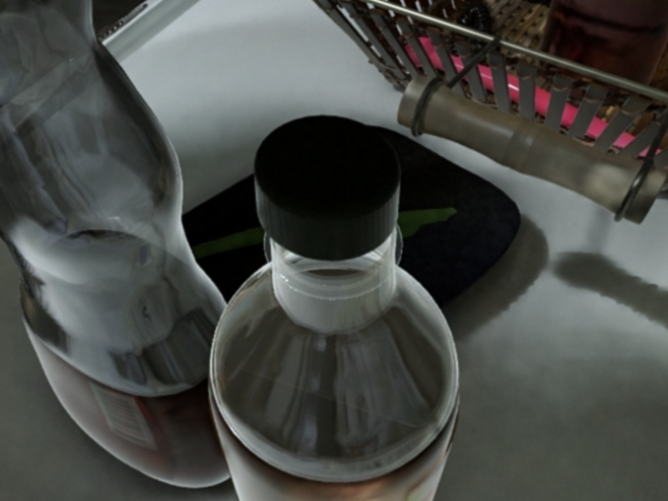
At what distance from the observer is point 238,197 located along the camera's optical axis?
15.19 inches

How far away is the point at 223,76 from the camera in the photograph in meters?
0.463

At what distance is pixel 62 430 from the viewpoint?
0.311 metres

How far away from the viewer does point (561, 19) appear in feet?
1.364

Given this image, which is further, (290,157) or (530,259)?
(530,259)

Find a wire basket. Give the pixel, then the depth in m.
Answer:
(531, 149), 0.258 m

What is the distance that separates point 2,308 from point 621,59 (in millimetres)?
352

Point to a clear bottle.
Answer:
(335, 474)

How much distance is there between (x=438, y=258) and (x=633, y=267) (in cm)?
10.1

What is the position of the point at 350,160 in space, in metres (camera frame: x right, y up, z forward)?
(0.003, 0.017, 0.142)

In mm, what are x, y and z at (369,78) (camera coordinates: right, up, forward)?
(21, 108, 461)

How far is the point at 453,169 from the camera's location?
15.22 inches

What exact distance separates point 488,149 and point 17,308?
237 millimetres

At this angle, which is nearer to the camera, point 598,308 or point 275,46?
point 598,308

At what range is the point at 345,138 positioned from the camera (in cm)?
14.5

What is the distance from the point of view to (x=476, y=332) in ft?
1.133

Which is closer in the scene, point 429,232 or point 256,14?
point 429,232

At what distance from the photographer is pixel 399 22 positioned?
0.355m

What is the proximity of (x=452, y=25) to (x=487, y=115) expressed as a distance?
0.300 ft
